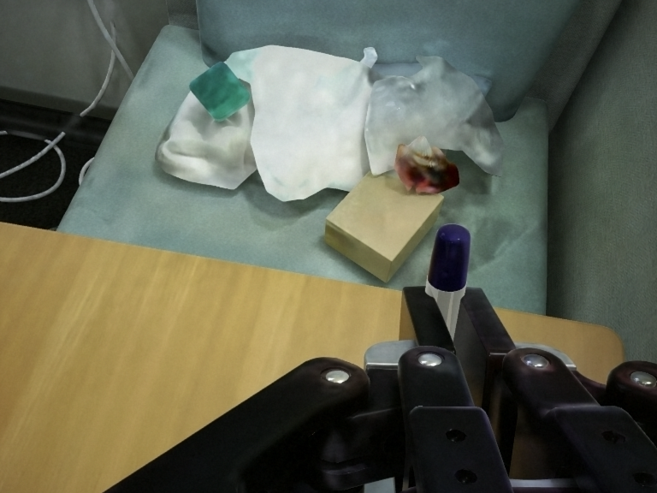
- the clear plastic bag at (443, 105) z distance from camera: 797 millimeters
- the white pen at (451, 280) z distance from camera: 155 millimeters
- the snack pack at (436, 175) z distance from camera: 772 millimeters
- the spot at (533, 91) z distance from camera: 1008 millimeters
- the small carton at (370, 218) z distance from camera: 771 millimeters
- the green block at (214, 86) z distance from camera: 796 millimeters
